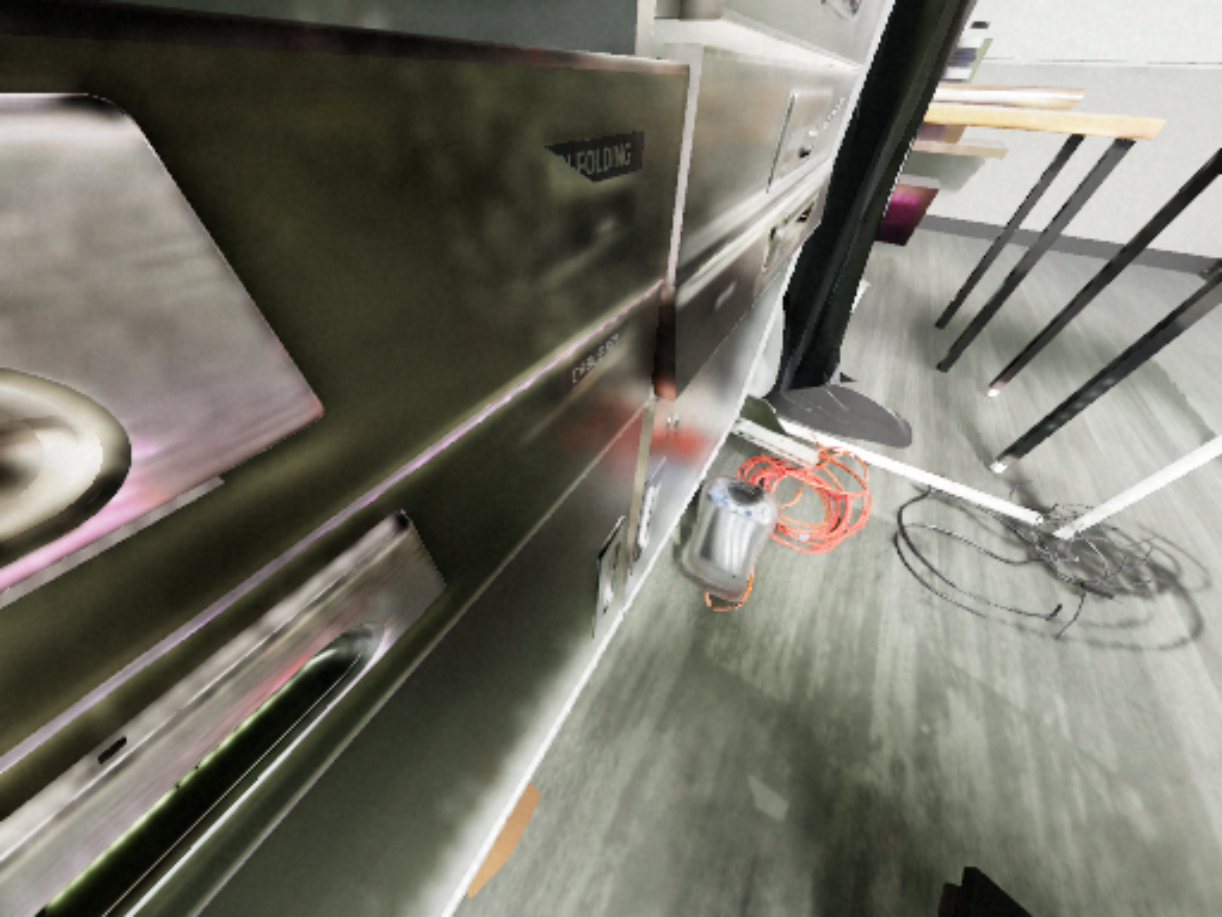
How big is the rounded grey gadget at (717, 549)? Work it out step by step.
True span ≈ 26.2 cm
Edge pixels: (699, 588), (750, 482)
Span in pixels = √((750 - 699)² + (588 - 482)²) = 118 px
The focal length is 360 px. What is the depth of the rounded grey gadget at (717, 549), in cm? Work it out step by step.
Depth = focal length · true span / span in pixels = 360 · 26.2 / 118 = 79.9 cm
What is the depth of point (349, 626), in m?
0.11
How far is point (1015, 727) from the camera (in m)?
0.64
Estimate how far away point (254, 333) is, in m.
0.06
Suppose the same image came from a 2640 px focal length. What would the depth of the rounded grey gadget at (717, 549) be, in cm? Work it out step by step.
Depth = focal length · true span / span in pixels = 2640 · 26.2 / 118 = 586.2 cm
